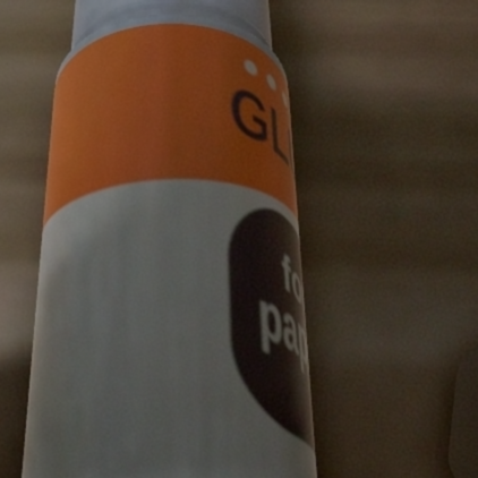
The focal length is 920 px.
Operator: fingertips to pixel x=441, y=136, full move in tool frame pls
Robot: right 3.8 cm; up 2.1 cm; forward 3.8 cm
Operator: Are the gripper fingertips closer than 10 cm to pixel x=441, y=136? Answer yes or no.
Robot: yes
